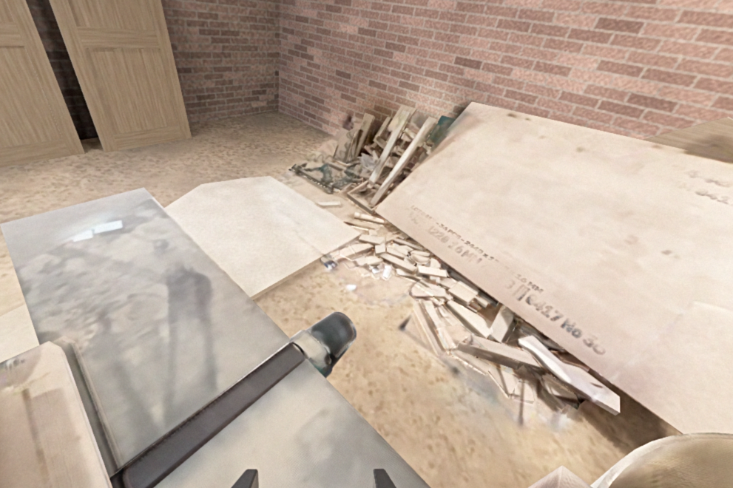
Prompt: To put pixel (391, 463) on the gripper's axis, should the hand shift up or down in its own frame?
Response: Down

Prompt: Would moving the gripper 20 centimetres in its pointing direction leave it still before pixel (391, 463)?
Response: Yep

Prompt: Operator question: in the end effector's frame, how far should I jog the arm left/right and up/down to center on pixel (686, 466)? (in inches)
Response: Right: 8.6 inches, down: 2.4 inches

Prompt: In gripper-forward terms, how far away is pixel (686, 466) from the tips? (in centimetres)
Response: Roughly 7.2 centimetres

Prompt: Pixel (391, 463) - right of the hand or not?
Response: Yep

